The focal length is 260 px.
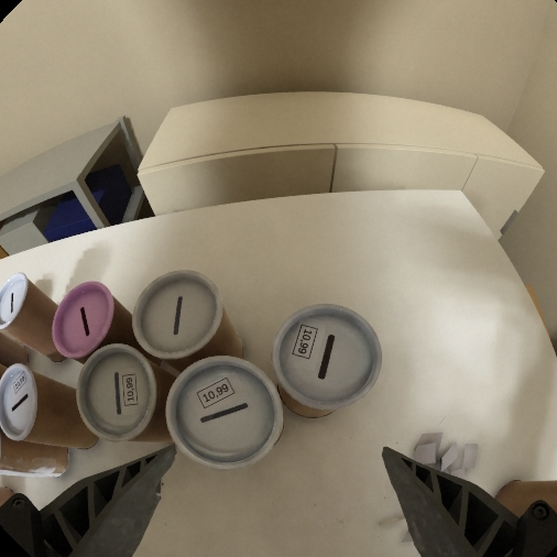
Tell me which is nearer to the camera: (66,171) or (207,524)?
(207,524)

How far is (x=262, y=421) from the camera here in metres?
0.143

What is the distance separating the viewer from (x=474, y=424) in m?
0.204

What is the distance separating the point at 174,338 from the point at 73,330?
10.4 centimetres

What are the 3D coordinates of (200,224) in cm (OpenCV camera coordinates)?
(-11.6, -8.1, 37.7)

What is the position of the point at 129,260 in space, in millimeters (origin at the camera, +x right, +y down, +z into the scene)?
(-219, -26, 344)

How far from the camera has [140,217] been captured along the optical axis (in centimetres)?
119.5

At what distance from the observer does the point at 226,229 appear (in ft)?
1.208

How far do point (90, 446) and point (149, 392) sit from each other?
6.67 inches

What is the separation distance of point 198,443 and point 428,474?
0.128m

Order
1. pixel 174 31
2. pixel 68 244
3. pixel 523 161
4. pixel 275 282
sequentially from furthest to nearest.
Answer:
pixel 523 161
pixel 174 31
pixel 68 244
pixel 275 282

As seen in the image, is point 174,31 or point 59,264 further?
point 174,31

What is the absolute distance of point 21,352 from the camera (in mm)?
240

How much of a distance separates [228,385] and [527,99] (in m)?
1.732

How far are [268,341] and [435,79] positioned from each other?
1218 mm

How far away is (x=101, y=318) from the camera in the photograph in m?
0.184

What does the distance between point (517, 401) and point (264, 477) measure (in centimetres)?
31.4

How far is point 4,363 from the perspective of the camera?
0.202 m

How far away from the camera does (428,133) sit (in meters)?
0.611

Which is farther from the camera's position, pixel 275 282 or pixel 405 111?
pixel 405 111

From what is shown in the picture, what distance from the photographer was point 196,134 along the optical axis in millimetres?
596

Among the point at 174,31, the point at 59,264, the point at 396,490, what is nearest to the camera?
the point at 396,490

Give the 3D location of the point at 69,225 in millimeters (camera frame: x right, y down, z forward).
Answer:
(-689, -171, 666)
